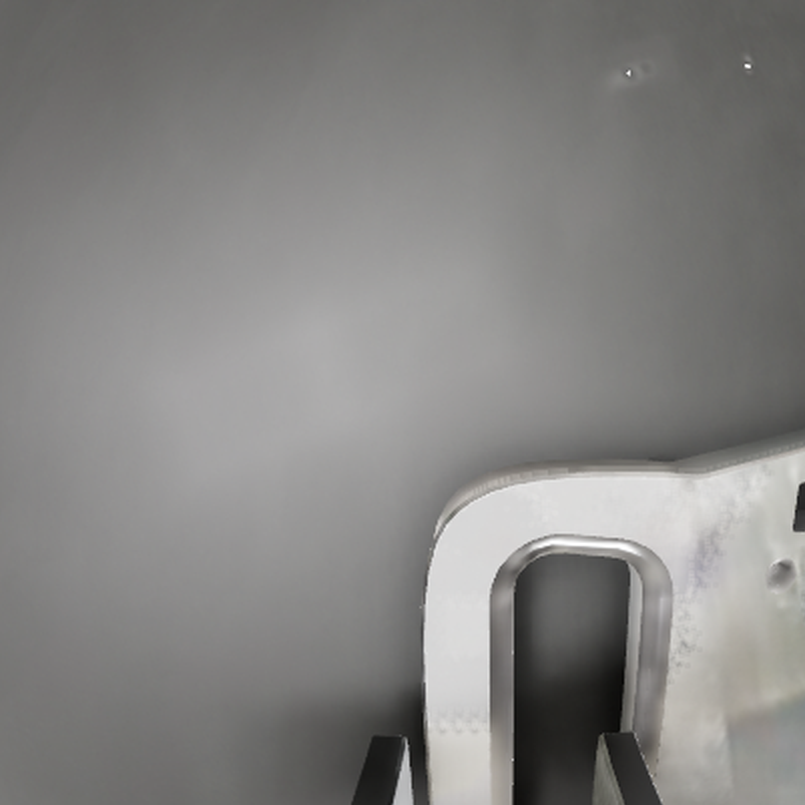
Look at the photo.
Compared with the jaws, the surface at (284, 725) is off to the left.
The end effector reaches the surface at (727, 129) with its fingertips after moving 0.056m to the right, 0.141m up and 0.027m forward.
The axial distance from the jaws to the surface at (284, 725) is 0.022m.
